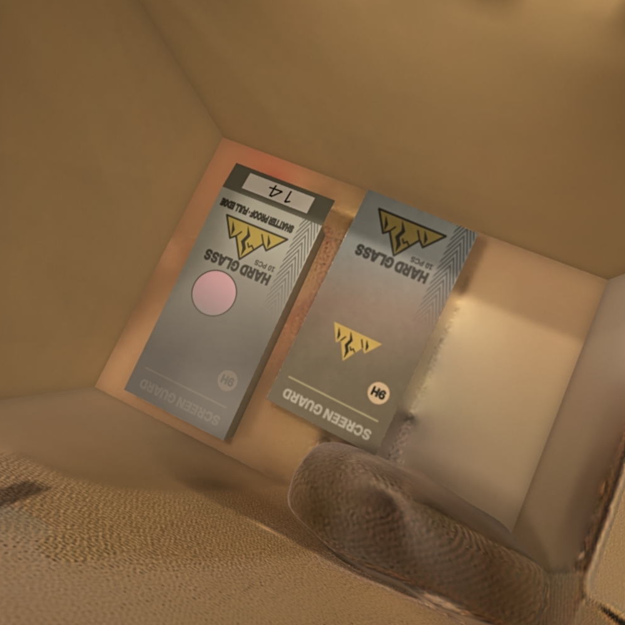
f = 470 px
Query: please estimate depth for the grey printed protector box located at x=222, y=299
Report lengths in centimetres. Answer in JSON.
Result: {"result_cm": 38.0}
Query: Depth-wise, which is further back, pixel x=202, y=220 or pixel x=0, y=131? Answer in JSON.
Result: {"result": "pixel x=202, y=220"}
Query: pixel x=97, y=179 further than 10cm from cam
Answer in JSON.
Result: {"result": true}
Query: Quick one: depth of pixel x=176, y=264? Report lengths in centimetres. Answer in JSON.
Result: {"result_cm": 41.8}
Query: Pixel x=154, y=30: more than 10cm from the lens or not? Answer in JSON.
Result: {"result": true}
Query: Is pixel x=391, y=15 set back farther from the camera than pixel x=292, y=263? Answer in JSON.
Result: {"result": false}
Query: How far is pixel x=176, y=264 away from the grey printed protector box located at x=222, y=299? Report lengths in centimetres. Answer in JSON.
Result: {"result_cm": 6.9}
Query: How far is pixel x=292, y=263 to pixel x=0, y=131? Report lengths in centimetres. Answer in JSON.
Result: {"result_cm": 20.5}
